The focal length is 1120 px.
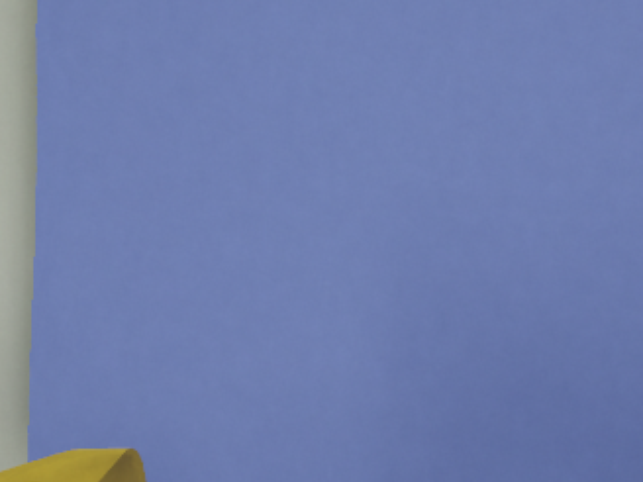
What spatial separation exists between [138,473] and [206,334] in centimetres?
7.4

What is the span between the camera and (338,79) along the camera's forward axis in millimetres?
163

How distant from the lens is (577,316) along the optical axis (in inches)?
6.40

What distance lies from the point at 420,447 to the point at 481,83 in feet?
0.179

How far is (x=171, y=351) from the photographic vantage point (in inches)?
6.71

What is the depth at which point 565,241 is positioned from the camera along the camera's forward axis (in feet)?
0.530

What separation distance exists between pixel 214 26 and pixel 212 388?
0.053 m

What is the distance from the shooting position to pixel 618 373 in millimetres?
163

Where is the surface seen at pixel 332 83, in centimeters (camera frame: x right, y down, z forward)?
(0.2, -2.3, 16.3)

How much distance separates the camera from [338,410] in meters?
0.168

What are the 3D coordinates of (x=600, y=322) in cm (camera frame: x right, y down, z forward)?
(4.1, 1.2, 16.2)

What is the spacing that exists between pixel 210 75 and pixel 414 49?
0.098 ft

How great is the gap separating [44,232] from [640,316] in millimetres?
89

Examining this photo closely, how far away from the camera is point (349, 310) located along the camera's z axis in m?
0.167

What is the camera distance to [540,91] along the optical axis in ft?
0.525

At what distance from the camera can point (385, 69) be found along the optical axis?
0.162 m

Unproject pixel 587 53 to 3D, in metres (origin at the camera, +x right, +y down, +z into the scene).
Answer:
(0.038, -0.027, 0.159)

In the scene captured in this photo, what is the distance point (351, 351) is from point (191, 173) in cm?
3.5
